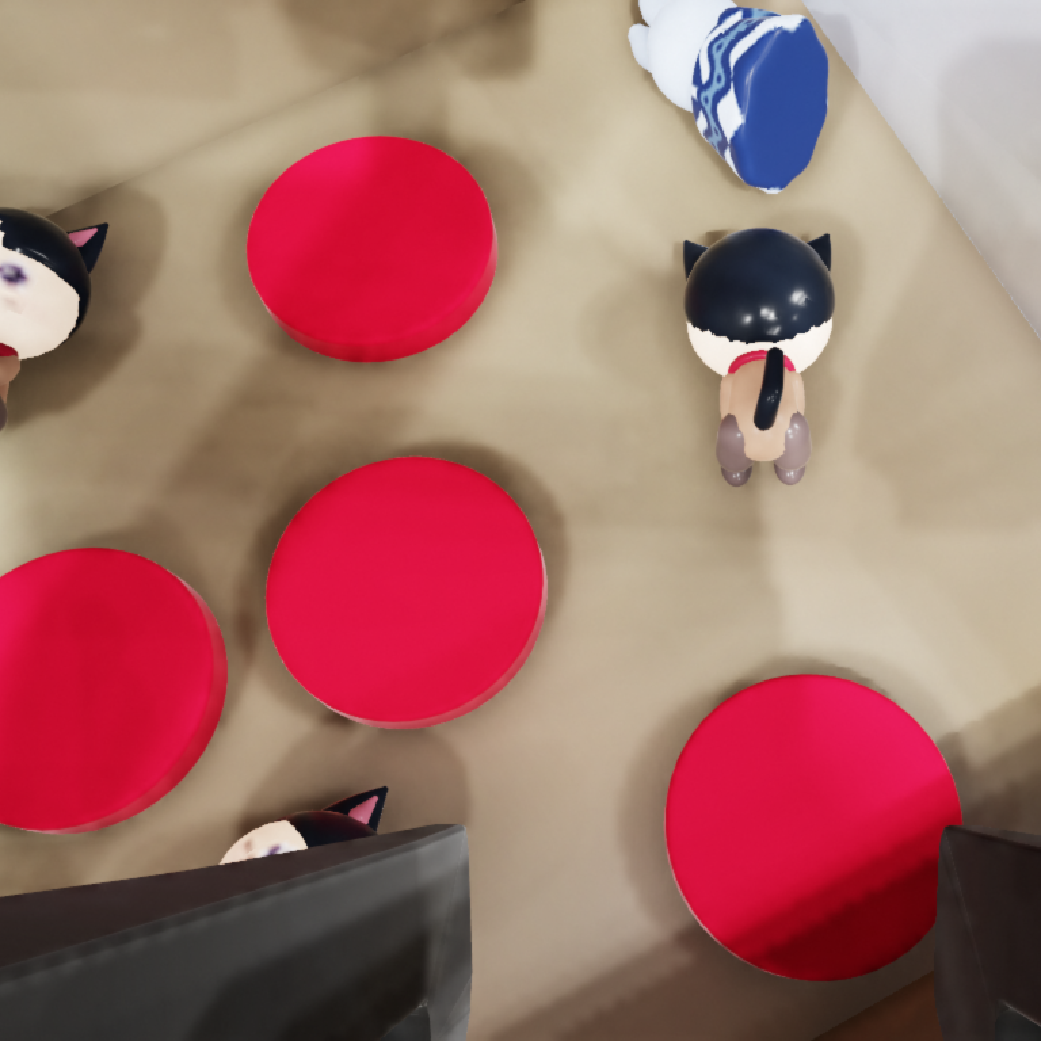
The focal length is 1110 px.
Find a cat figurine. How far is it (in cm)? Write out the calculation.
Location: (735, 292)
Opposite edges: (759, 227), (759, 460)
Span in the image = 460 - 227 = 233 px
Real span: about 4.0 cm
Depth = focal length * real span / span in the image = 1110 * 4.0 / 233 = 19.1 cm
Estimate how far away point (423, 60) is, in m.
0.226
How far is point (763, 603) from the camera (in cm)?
18.6
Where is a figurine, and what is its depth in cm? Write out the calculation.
Location: (701, 52)
Opposite edges: (692, 112), (799, 15)
Span in the image = sqrt((799 - 692)^2 + (112 - 15)^2) = 144 px
Real span: about 2.6 cm
Depth = focal length * real span / span in the image = 1110 * 2.6 / 144 = 20.0 cm
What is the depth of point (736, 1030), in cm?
16.4
